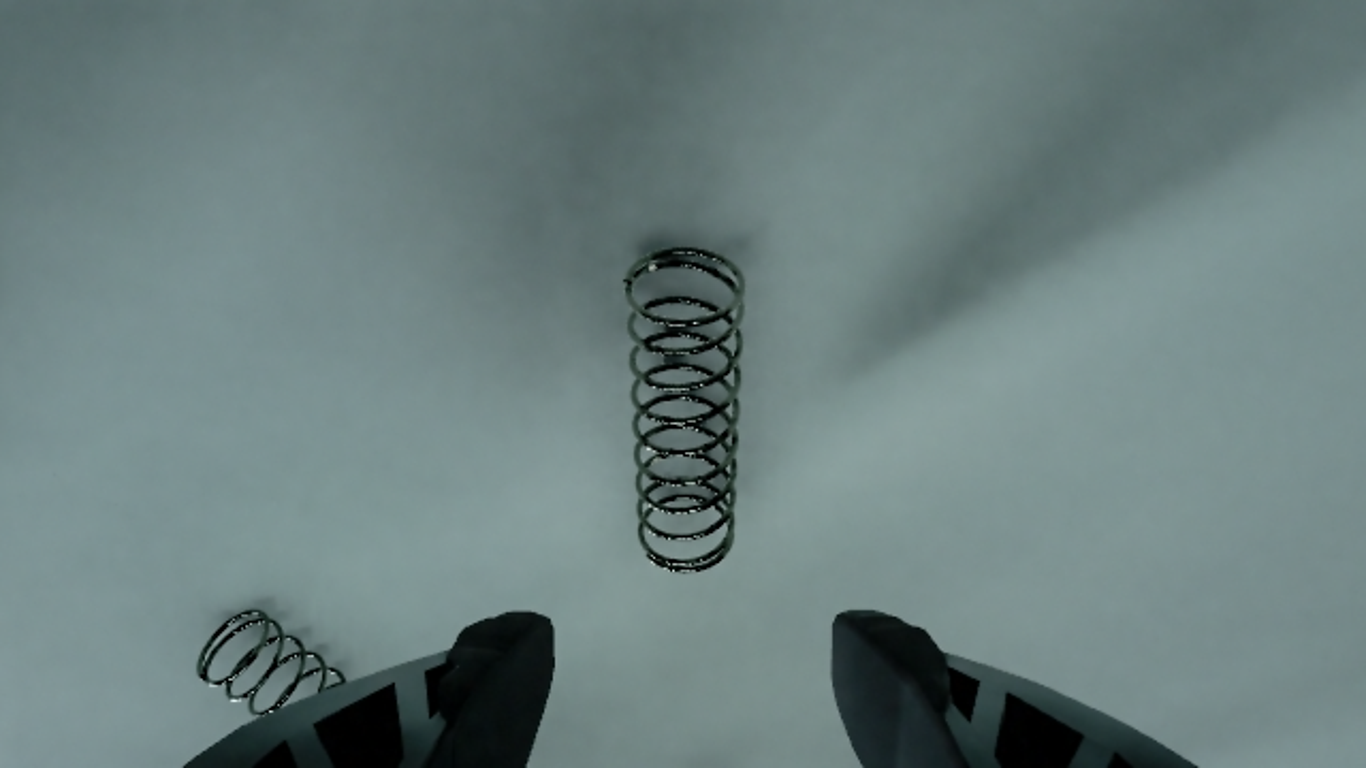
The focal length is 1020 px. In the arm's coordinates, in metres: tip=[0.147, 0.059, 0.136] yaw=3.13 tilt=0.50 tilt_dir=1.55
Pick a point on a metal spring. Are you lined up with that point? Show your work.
Metal spring: pixel (669, 566)
Where the gripper would land: (701, 401)
Offset right in the image ≈ -0.005 m
Offset up in the image ≈ -0.022 m
Image right, in the arm's axes = (cos(yaw), sin(yaw)) = (cos(3.13), sin(3.13)) = (-1.000, 0.012)
Image up, in the arm's axes = (-sin(yaw), cos(yaw)) = (-0.012, -1.000)
Move = offset right · image right + offset up · image up = -0.005 · (-1.000, 0.012) + (-0.022) · (-0.012, -1.000) = (0.005, 0.022) m
Goal = tip + move = (0.147, 0.059) + (0.005, 0.022) = (0.152, 0.081) m
Distance to move = √(0.005² + 0.022²) = 0.023 m
Lined up (within 0.02 m)? 0.023 ≥ 0.02, so no
